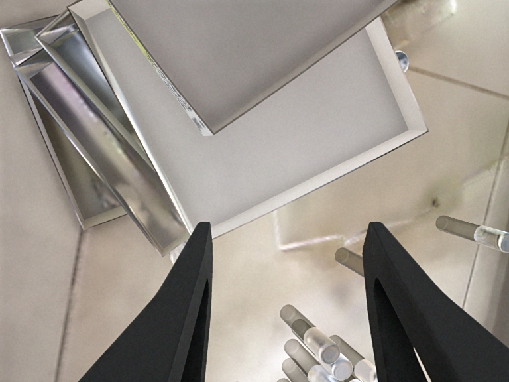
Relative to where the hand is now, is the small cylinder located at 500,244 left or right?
right
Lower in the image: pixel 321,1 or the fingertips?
the fingertips
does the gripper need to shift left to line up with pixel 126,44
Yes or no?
yes
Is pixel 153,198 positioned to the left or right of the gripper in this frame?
left
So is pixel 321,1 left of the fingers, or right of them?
right
